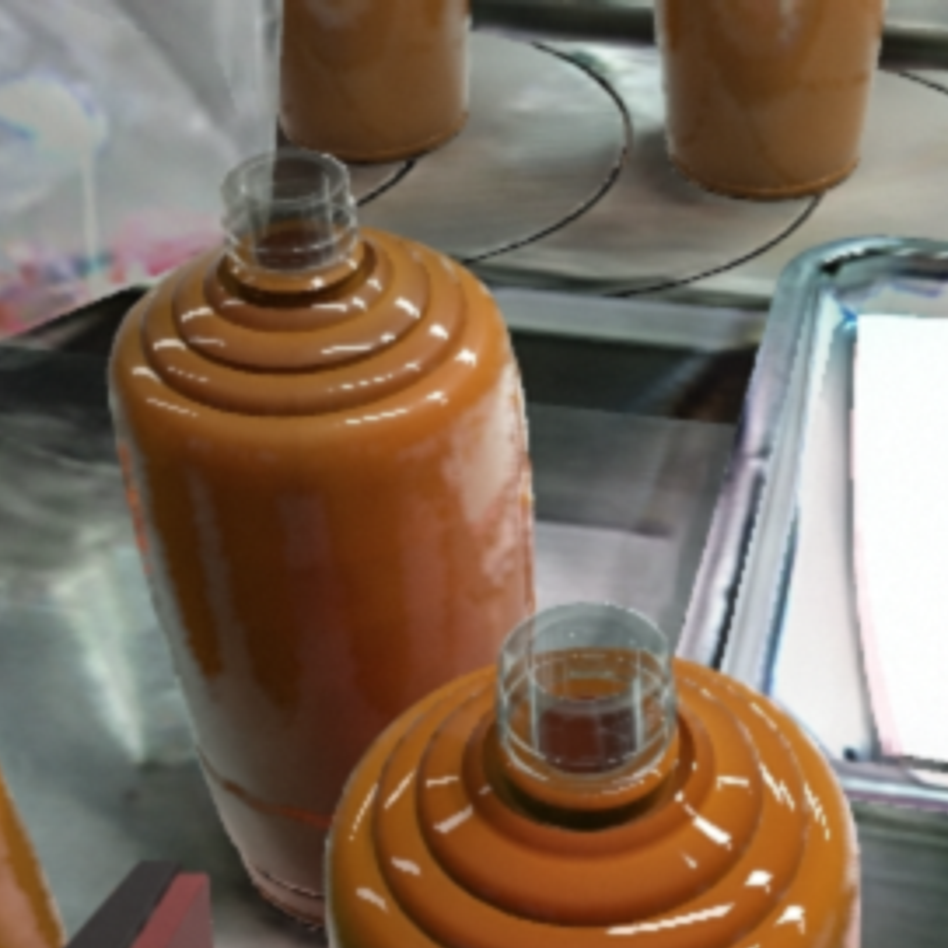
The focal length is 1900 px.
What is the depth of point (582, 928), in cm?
27.0
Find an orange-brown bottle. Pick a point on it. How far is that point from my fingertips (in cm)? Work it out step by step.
Where the fingertips would meet: pixel (629, 911), depth: about 21.4 cm
Orange-brown bottle: pixel (246, 425), depth: about 36.7 cm
Ahead = object depth - fingertip depth = 36.7 - 21.4 = 15.3 cm
Right of the fingertips: about -7.5 cm
Down from the fingertips: about -7.1 cm
Total distance = sqrt(ahead^2 + right^2 + down^2) = sqrt(15.3^2 + (-7.5)^2 + (-7.1)^2) = 18.5 cm
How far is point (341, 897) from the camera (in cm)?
28.5
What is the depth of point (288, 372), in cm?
36.9
